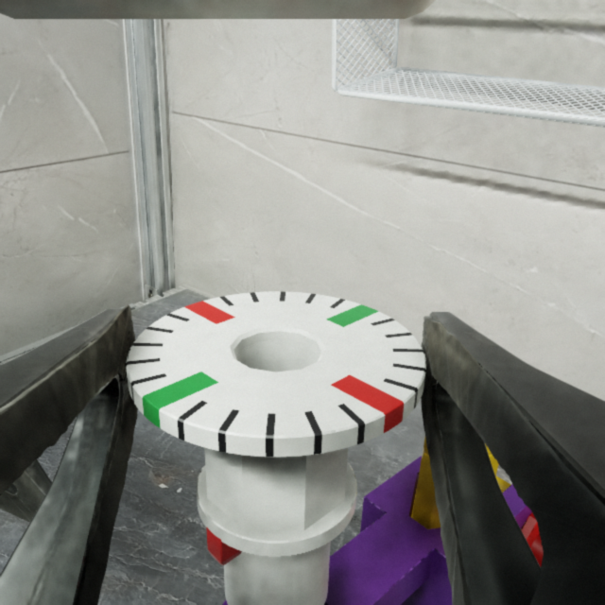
From the viewpoint of this photo, the white flanged cylinder @ (258, 512) is 113 mm away.
From the viewpoint of this photo, the wire mesh basket @ (470, 77) is 504 mm away.
From the viewpoint of this photo, the spot at (163, 143) is 779 mm away.
From the viewpoint of this photo, the spot at (298, 430) is 90 mm away.
From the viewpoint of this photo, the spot at (8, 481) is 69 mm away.
From the viewpoint of this photo, the spot at (364, 445) is 528 mm away.
